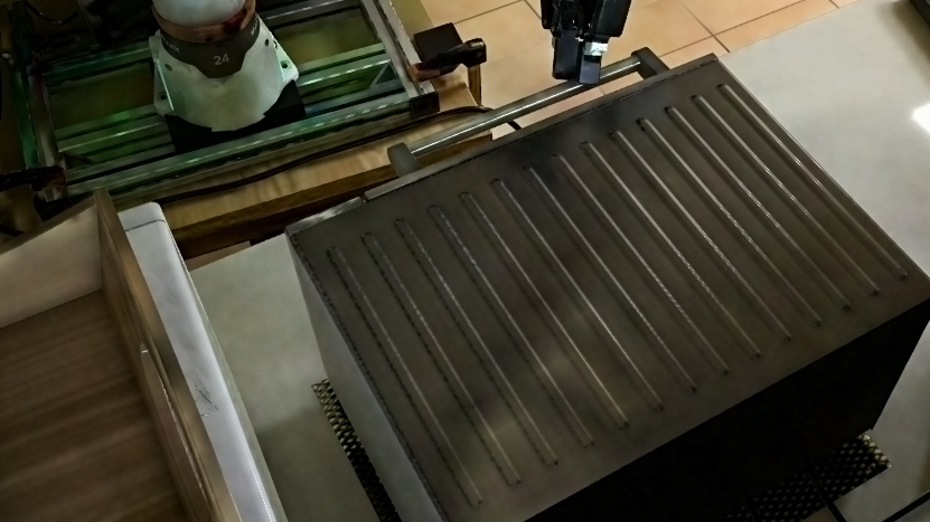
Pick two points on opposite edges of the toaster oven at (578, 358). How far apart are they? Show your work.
Physical span ≈ 53.0 cm
Opposite edges: (344, 450), (889, 237)
Apparent span = √((889 - 344)² + (450 - 237)²) = 585 px
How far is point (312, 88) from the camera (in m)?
1.480
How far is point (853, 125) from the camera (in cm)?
129.6
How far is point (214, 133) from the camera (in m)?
1.389
